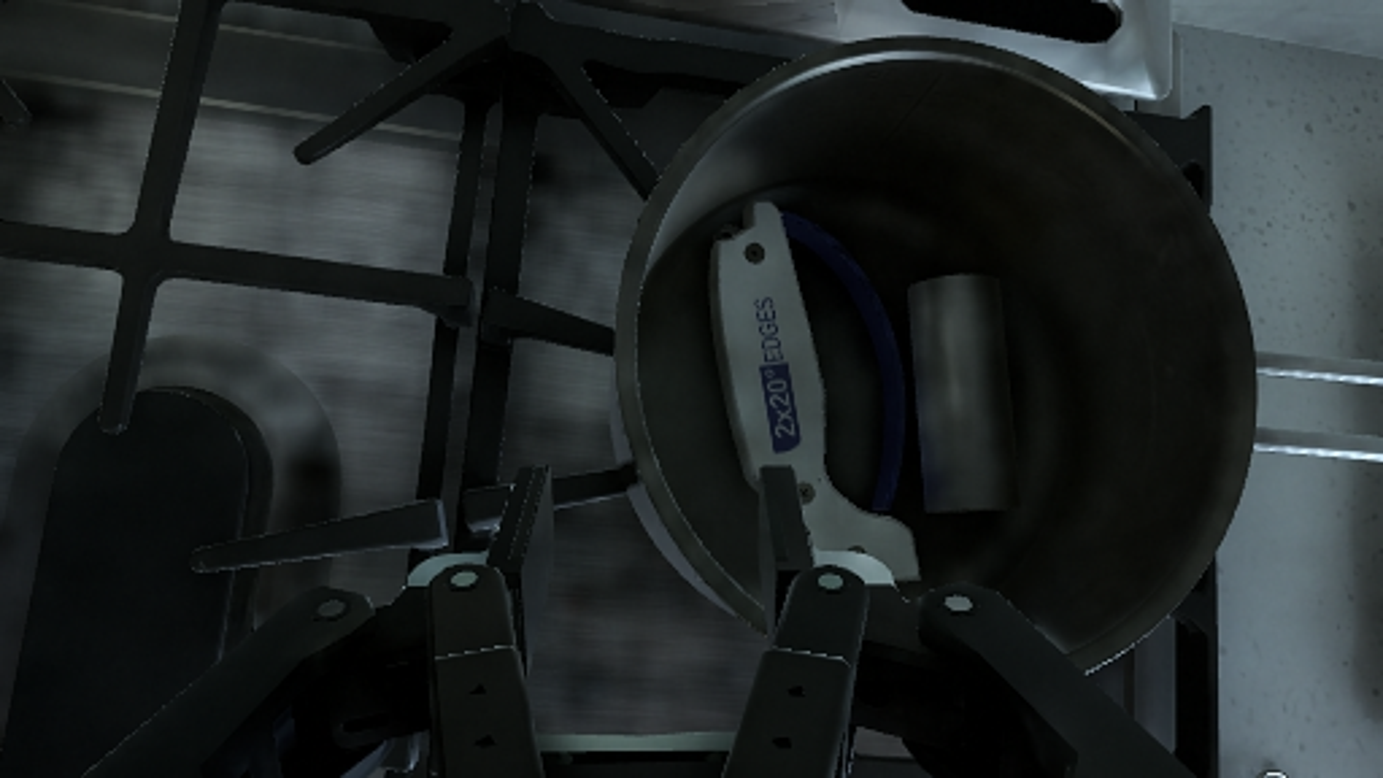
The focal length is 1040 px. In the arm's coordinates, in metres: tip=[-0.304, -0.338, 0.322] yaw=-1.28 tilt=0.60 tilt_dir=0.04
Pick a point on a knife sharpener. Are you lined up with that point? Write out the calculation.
Knife sharpener: at (741, 274)
Going straight down, the gripper lands at: (586, 534)
Gap right in the image ≈ 0.045 m
Gap up in the image ≈ 0.085 m
Image right, in the arm's axes = (cos(yaw), sin(yaw)) = (cos(-1.28), sin(-1.28)) = (0.287, -0.958)
Image up, in the arm's axes = (-sin(yaw), cos(yaw)) = (0.958, 0.287)
Move = gap right × image right + gap up × image up = 0.045 × (0.287, -0.958) + 0.085 × (0.958, 0.287) = (0.094, -0.019) m
Goal = tip + move = (-0.304, -0.338) + (0.094, -0.019) = (-0.210, -0.357) m
Distance to move = √(0.094² + (-0.019)²) = 0.096 m
Lined up (within 0.02 m)? 0.096 ≥ 0.02, so no
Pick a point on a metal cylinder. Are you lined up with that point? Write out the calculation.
Metal cylinder: at (979, 393)
Going straight down, the gripper lands at: (586, 534)
Gap right in the image ≈ 0.120 m
Gap up in the image ≈ 0.043 m
Image right, in the arm's axes = (cos(yaw), sin(yaw)) = (cos(-1.28), sin(-1.28)) = (0.287, -0.958)
Image up, in the arm's axes = (-sin(yaw), cos(yaw)) = (0.958, 0.287)
Move = gap right × image right + gap up × image up = 0.120 × (0.287, -0.958) + 0.043 × (0.958, 0.287) = (0.076, -0.103) m
Goal = tip + move = (-0.304, -0.338) + (0.076, -0.103) = (-0.228, -0.441) m
Distance to move = √(0.076² + (-0.103)²) = 0.128 m
Lined up (within 0.02 m)? 0.128 ≥ 0.02, so no
